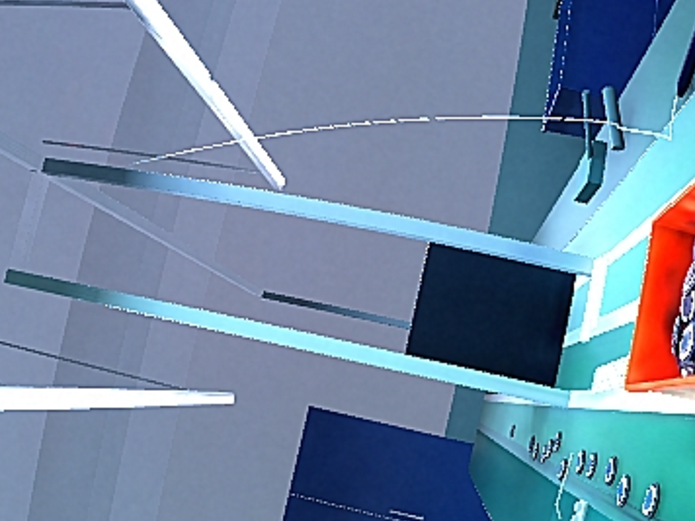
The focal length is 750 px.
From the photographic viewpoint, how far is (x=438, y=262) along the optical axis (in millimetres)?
2035

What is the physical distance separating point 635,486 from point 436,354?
102.0cm

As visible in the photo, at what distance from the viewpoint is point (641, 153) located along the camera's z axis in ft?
4.74

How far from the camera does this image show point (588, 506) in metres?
1.23

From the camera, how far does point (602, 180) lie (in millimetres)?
1860

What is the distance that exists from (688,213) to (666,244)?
0.239 feet

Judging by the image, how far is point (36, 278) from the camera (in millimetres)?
1878

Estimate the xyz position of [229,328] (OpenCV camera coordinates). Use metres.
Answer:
(-0.287, 0.165, 1.791)

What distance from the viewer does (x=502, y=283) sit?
2005 millimetres

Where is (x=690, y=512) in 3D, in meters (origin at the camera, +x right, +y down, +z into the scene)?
(0.394, 0.274, 0.751)

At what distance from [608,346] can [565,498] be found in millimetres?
329

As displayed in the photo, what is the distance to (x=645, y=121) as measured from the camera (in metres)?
1.45

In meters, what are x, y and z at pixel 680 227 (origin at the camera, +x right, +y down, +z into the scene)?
(0.411, -0.049, 0.863)

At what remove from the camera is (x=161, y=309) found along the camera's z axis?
182.0 cm

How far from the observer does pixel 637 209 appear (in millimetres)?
1396
